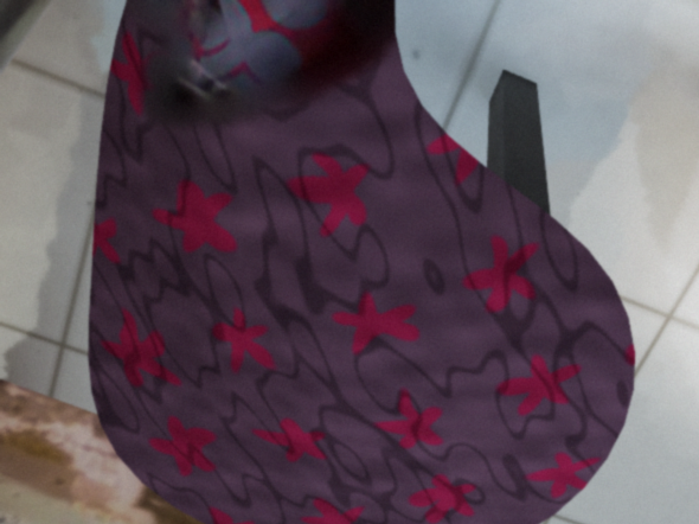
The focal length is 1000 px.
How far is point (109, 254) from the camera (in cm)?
56.7
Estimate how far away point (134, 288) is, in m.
0.572
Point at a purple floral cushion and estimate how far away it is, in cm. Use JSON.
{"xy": [405, 308], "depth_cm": 54.8}
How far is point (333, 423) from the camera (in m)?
0.591
